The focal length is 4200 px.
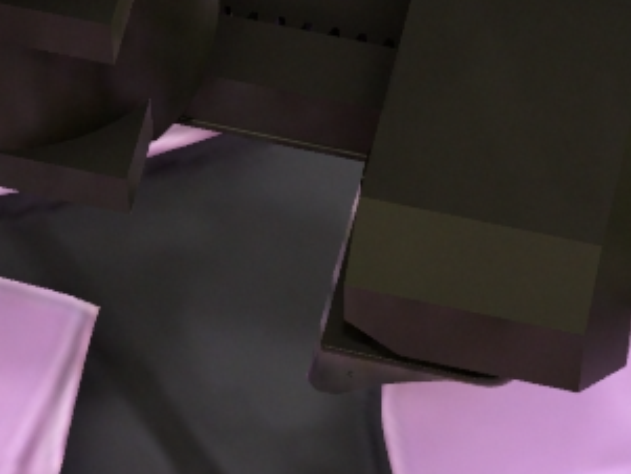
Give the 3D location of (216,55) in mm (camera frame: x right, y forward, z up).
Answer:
(-14, 583, 25)

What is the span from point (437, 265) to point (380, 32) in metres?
0.042

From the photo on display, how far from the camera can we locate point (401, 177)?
568 millimetres

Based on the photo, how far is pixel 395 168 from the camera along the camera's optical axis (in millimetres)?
568

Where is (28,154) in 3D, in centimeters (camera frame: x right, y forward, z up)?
(-3.9, 56.5, 1.1)

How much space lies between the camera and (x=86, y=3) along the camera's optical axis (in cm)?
52.8

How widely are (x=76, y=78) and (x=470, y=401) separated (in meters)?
0.240

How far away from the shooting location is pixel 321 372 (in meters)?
0.628

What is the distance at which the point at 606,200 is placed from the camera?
22.28 inches

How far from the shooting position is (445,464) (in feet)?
2.532

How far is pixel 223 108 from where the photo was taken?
58.9cm

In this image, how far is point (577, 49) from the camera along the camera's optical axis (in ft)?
1.892

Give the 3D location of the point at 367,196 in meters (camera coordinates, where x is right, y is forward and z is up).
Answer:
(0.007, 0.566, 0.006)

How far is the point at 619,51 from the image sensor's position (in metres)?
0.576

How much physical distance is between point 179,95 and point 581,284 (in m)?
0.062
